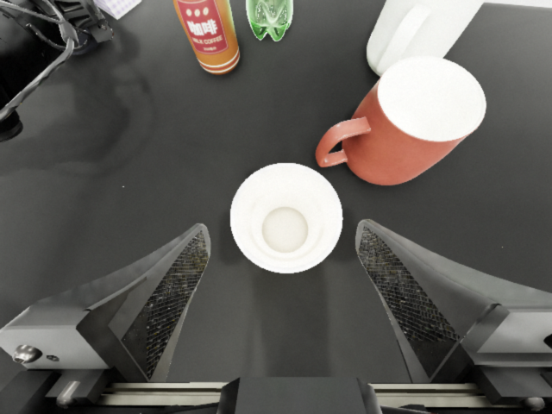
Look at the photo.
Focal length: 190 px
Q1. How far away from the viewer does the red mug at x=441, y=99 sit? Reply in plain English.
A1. Somewhere near 17.5 cm.

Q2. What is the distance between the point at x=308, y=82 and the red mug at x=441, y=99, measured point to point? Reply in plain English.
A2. About 15.5 cm, straight-line.

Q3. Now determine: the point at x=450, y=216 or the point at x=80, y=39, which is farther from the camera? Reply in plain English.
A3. The point at x=80, y=39 is the farther one.

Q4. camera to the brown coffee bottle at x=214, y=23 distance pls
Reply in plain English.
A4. Estimated at 20.5 cm.

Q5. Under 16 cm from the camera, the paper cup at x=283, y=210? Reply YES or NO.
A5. NO

